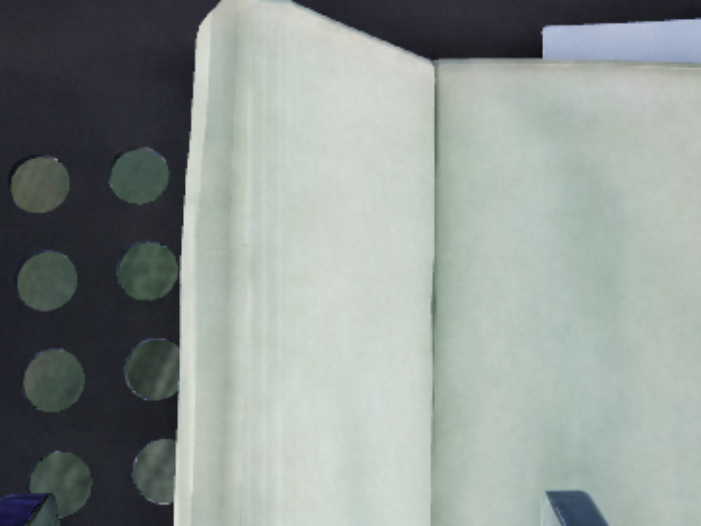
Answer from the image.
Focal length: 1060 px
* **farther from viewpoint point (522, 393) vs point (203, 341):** Point (522, 393).
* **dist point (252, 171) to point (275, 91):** 0.016 m.
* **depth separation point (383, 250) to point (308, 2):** 0.048 m.
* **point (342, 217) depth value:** 0.200 m.
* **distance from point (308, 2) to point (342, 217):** 0.079 m.
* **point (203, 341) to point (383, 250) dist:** 0.043 m.
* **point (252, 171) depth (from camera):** 0.187 m.
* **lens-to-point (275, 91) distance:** 0.191 m.
